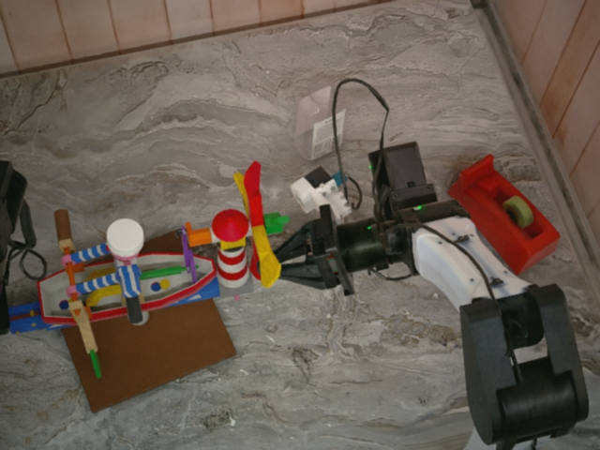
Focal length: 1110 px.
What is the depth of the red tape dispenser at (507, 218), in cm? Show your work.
Actual span ≈ 15.5 cm
Edges: (465, 168), (542, 259)
Apparent span = √((542 - 465)² + (259 - 168)²) = 119 px
Depth = focal length × actual span / apparent span = 1110 × 15.5 / 119 = 144.6 cm
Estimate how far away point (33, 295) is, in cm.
141.8
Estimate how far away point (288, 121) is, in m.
1.55
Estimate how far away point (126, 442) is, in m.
1.34
